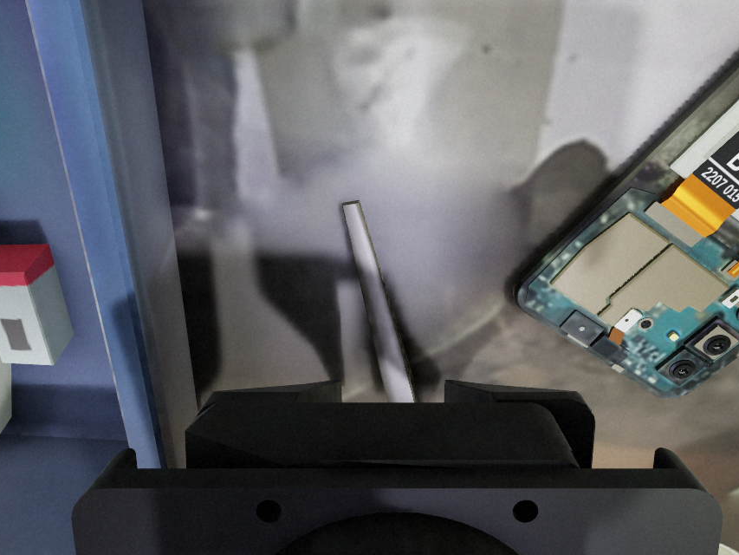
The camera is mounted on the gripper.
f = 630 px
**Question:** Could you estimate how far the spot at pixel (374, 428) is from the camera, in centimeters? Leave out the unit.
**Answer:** 11.8

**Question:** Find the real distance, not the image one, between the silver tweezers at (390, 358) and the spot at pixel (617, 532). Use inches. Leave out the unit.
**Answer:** 4.1

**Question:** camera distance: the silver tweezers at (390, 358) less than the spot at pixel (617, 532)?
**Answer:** No

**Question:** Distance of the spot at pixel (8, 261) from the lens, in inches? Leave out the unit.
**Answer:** 6.8

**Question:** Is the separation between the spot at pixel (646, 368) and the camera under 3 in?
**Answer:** No

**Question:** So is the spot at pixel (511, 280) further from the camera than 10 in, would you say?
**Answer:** No

